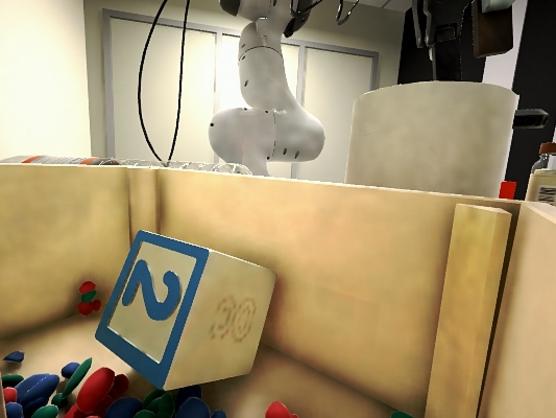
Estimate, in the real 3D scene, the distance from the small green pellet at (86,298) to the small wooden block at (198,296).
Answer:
6.7 centimetres
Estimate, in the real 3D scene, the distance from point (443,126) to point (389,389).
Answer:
10.0 centimetres
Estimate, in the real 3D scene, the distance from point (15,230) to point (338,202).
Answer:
9.8 centimetres
